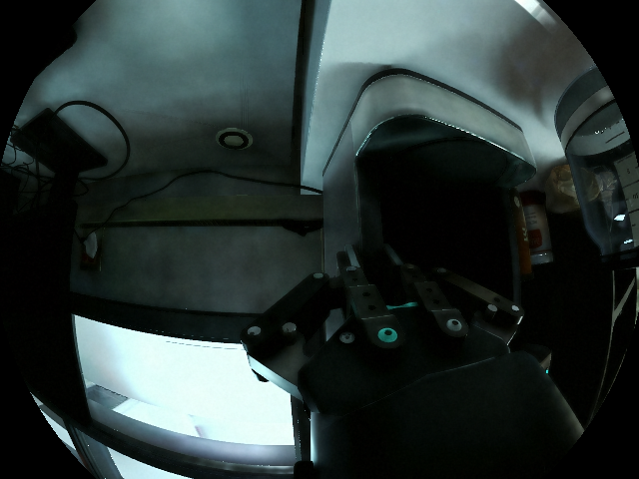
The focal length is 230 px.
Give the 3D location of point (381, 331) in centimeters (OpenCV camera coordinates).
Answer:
(2.0, 2.9, 6.5)

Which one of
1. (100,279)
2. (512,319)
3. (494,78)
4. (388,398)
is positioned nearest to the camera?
(388,398)

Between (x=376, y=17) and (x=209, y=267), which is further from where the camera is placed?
(x=209, y=267)

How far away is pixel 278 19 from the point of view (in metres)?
0.163

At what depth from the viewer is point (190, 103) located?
27.8cm

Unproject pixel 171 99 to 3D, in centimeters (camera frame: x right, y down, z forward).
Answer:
(-23.7, -22.5, 25.7)

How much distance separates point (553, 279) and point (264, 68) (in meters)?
0.641

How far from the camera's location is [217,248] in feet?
1.614

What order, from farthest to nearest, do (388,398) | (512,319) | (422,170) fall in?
(422,170)
(512,319)
(388,398)

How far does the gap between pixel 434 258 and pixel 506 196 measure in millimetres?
124

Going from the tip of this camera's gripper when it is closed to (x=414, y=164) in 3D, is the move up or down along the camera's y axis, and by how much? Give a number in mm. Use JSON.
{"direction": "up", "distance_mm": 77}

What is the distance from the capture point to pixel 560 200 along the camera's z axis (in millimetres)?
208

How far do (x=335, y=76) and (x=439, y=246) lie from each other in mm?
233

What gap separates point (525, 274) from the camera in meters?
0.231

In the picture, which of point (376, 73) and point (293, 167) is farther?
point (293, 167)

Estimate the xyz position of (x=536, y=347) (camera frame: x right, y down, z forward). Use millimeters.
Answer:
(219, 109, 132)

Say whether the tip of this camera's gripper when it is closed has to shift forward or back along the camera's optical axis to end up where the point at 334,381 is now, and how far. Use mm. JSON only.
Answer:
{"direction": "back", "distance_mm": 108}

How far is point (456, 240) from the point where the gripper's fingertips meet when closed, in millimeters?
167

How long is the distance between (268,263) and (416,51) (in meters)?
0.473

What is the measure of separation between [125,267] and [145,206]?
19.3cm

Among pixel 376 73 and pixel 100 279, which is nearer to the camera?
pixel 376 73

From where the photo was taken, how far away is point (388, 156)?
0.165 metres

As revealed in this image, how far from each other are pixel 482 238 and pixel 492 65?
0.196 metres

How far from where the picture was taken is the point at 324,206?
0.265 m

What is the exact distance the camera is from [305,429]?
1.363ft

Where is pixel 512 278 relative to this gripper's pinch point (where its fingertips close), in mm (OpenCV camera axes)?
(175, 31, 13)

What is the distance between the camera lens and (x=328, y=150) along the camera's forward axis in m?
0.238
